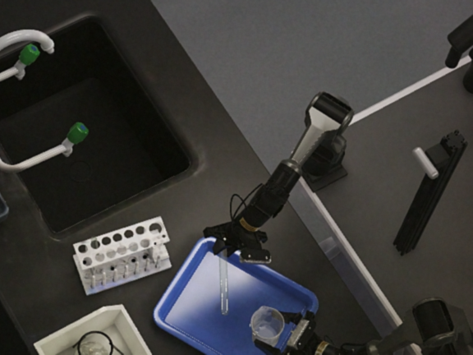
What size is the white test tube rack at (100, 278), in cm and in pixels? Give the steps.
Physical size: about 24.5 cm
Opposite edges: (78, 270), (169, 240)
Size in the image = sqrt((169 - 78)^2 + (270 - 240)^2) = 96 px
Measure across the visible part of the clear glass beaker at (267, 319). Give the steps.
Physical size: about 8.3 cm
Opposite edges: (262, 341), (271, 307)
Size in the image = sqrt((271 - 262)^2 + (341 - 307)^2) = 35 px
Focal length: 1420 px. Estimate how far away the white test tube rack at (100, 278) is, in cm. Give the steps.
Depth = focal length * physical size / size in the image = 1420 * 24.5 / 96 = 362.4 cm
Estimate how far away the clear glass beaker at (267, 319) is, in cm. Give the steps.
Depth = focal length * physical size / size in the image = 1420 * 8.3 / 35 = 336.7 cm
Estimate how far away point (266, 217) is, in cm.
319.4
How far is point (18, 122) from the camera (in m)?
4.041
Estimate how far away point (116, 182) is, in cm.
397.7
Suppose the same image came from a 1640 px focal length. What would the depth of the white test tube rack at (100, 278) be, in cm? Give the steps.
Depth = focal length * physical size / size in the image = 1640 * 24.5 / 96 = 418.5 cm
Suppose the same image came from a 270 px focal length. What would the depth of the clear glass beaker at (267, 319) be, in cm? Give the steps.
Depth = focal length * physical size / size in the image = 270 * 8.3 / 35 = 64.0 cm
